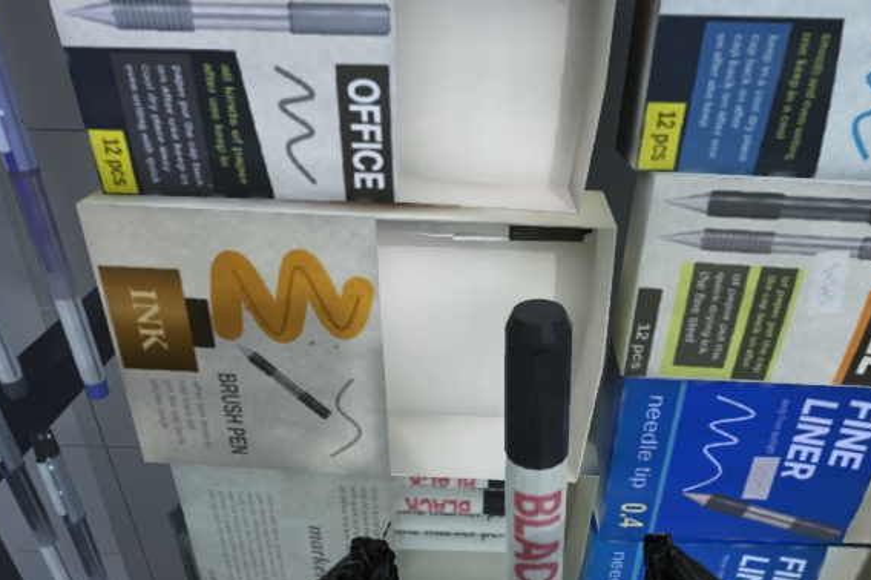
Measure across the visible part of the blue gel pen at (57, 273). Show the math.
Physical span ≈ 8.7 cm
Endpoints: (26, 178), (100, 400)
Apparent span = √((100 − 26)² + (400 − 178)²) = 234 px
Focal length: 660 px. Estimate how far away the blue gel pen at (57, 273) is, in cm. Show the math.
Depth = focal length × physical span / apparent span = 660 × 8.7 / 234 = 24.5 cm
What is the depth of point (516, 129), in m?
0.208
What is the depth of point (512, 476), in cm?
10.6
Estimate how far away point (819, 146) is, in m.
0.186
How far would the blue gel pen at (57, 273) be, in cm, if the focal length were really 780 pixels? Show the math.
Depth = focal length × physical span / apparent span = 780 × 8.7 / 234 = 29.0 cm
